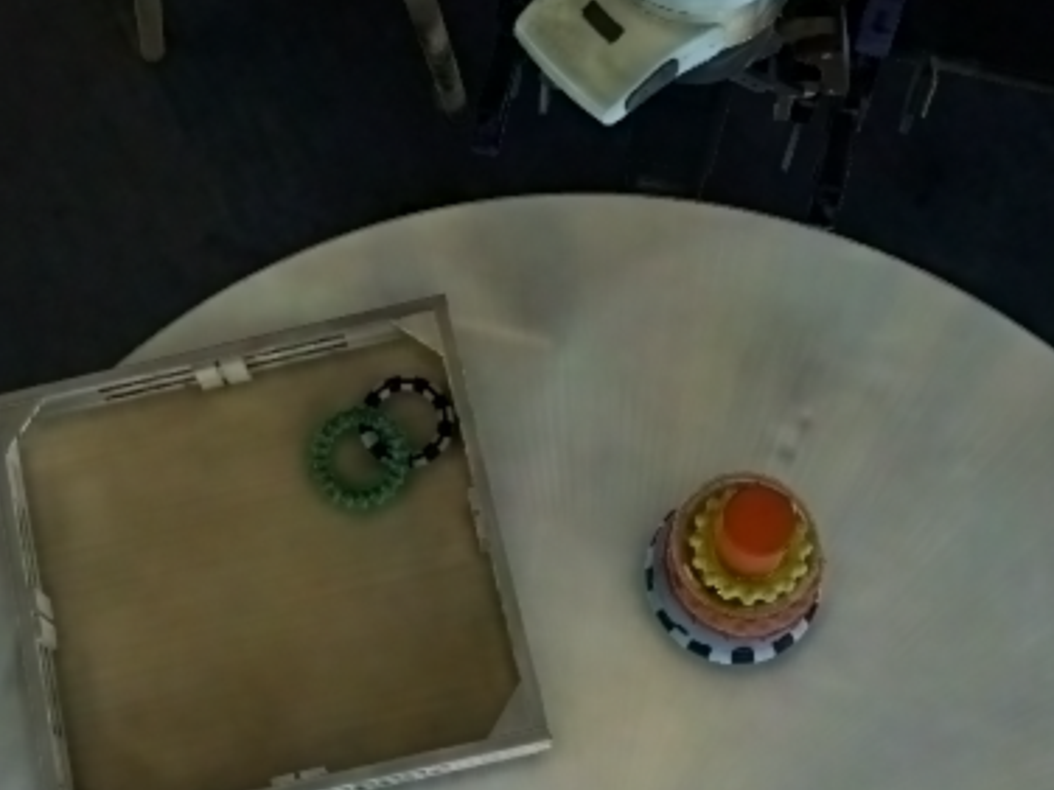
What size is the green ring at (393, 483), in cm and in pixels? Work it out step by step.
Actual size ≈ 6.2 cm
Edges: (358, 409), (358, 507)
Size in the image = 507 - 409 = 98 px
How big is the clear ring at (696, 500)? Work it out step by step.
Actual size ≈ 8.3 cm
Edges: (692, 490), (798, 596)
Size in the image = sqrt((798 - 692)^2 + (596 - 490)^2) = 150 px
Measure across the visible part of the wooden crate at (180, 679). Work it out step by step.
Actual size ≈ 30.0 cm
Edges: (19, 627), (498, 521)
Size in the image = sqrt((498 - 19)^2 + (627 - 521)^2) = 491 px
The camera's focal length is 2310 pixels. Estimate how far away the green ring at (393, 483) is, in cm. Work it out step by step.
Depth = focal length * actual size / size in the image = 2310 * 6.2 / 98 = 146.1 cm
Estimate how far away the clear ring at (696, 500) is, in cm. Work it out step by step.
Depth = focal length * actual size / size in the image = 2310 * 8.3 / 150 = 127.8 cm
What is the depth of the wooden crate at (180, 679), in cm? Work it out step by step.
Depth = focal length * actual size / size in the image = 2310 * 30.0 / 491 = 141.1 cm
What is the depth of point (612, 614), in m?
1.431
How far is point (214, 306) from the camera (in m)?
1.527
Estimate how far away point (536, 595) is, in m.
1.440
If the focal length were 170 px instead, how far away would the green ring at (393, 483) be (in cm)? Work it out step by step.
Depth = focal length * actual size / size in the image = 170 * 6.2 / 98 = 10.8 cm
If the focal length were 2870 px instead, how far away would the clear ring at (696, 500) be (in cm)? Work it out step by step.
Depth = focal length * actual size / size in the image = 2870 * 8.3 / 150 = 158.8 cm
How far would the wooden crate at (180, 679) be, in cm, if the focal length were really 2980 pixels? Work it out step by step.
Depth = focal length * actual size / size in the image = 2980 * 30.0 / 491 = 182.1 cm
